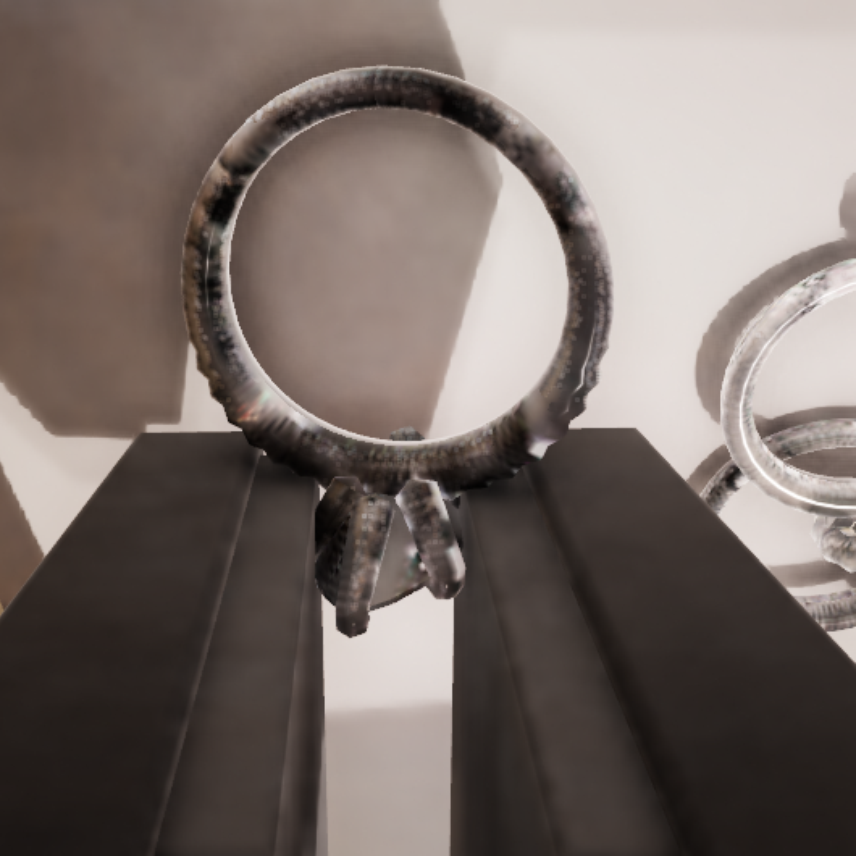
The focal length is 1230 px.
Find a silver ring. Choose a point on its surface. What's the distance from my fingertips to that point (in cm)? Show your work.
Where the fingertips would meet: pixel (387, 679), depth ~ 6.8 cm
Silver ring: pixel (385, 509), depth ~ 5.6 cm
Forward = object depth - fingertip depth = 5.6 - 6.8 = -1.2 cm
Right of the fingertips ~ -0.1 cm
Down from the fingertips ~ -0.9 cm
Straight-line distance = sqrt(forward**2 + right**2 + down**2) = sqrt((-1.2)**2 + (-0.1)**2 + (-0.9)**2) = 1.5 cm
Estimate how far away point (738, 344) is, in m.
0.078
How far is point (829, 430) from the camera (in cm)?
8.3
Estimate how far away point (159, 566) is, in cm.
4.7
